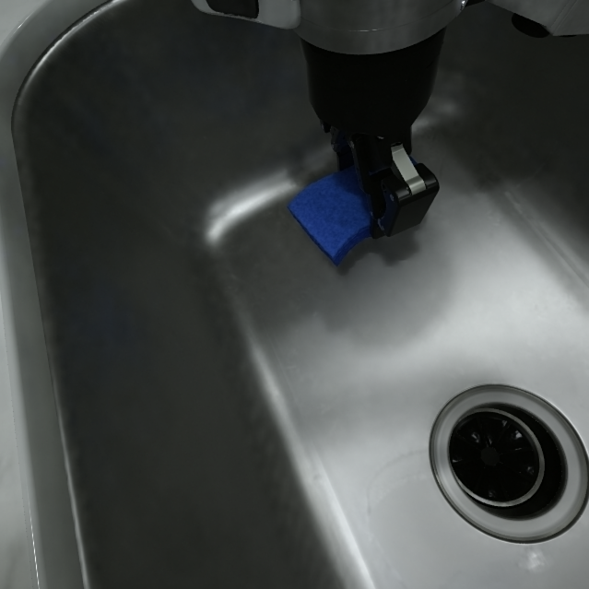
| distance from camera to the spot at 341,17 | 0.157 meters |
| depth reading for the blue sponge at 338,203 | 0.331 meters |
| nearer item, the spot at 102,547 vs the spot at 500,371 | The spot at 102,547 |
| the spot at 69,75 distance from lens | 0.273 meters |
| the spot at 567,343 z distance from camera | 0.333 meters |
